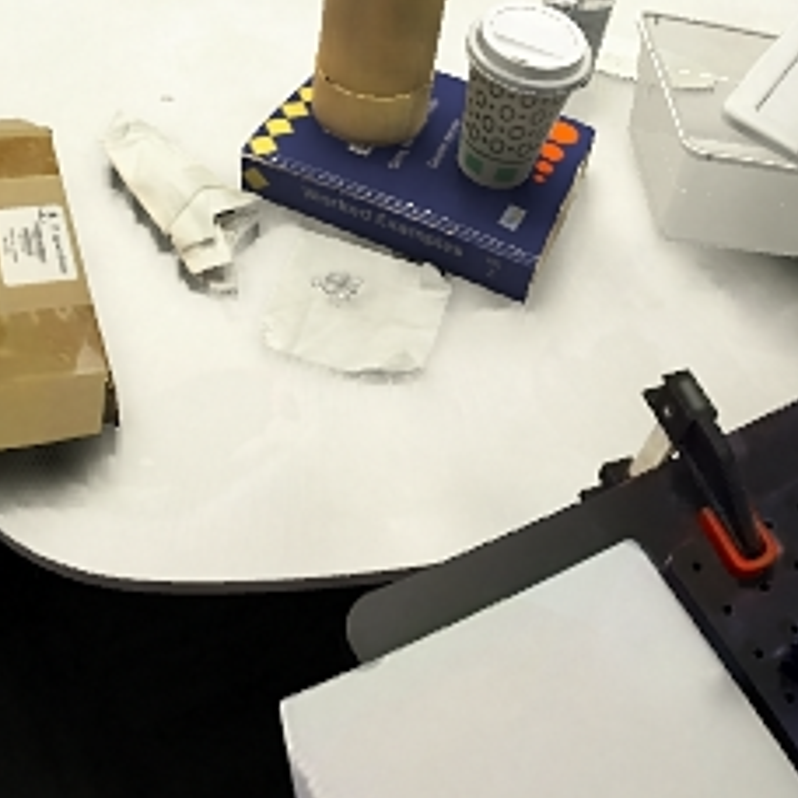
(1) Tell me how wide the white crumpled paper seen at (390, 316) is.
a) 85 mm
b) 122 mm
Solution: b
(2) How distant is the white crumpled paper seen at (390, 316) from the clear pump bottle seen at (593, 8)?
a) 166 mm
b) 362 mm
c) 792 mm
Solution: b
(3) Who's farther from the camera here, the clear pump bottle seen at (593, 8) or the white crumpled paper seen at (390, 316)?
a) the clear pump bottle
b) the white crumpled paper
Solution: a
